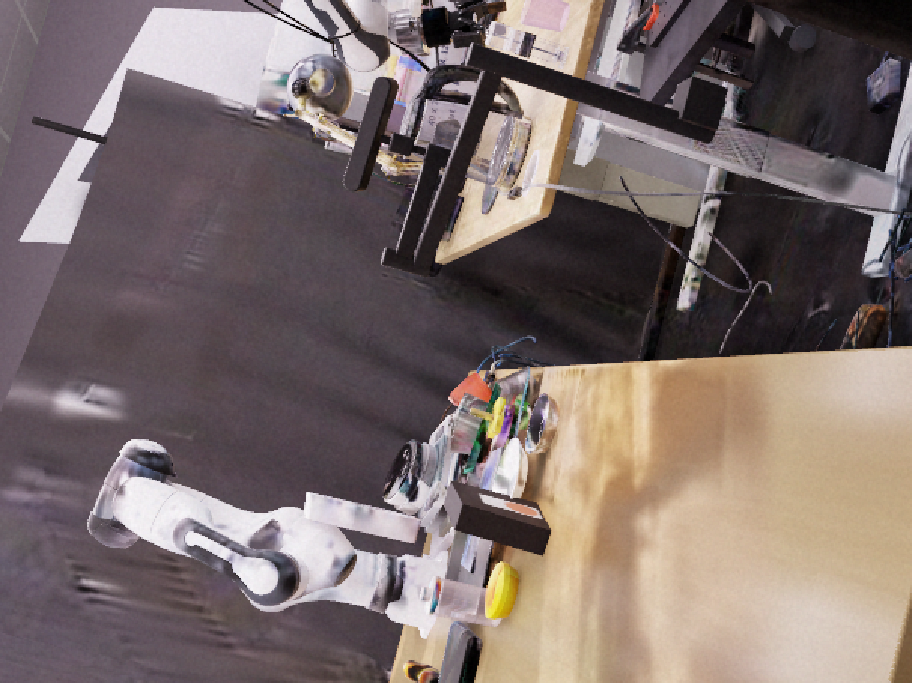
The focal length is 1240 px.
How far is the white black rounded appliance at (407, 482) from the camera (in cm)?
258.8
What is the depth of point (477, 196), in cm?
290.7
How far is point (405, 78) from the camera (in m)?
3.53
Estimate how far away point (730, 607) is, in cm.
129.3
